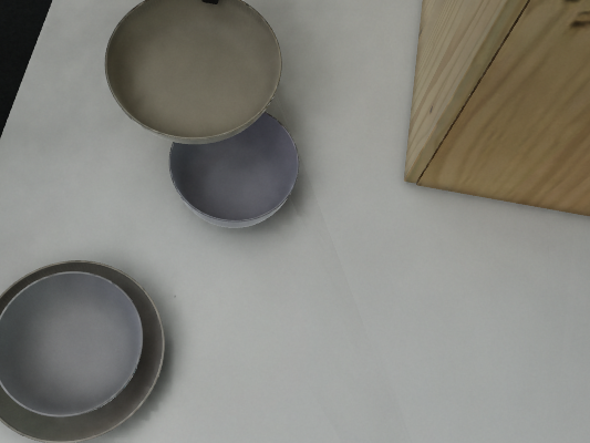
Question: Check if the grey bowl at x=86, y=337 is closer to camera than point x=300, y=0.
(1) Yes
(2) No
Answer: 1

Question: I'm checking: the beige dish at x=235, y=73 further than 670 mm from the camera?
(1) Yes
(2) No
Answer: 1

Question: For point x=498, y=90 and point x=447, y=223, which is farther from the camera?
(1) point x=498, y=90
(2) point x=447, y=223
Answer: 2

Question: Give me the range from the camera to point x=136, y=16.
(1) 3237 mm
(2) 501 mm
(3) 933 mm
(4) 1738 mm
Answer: 3

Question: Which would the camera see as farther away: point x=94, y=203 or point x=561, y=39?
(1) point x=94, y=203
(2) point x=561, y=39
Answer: 1

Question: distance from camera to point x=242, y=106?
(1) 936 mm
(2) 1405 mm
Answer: 1

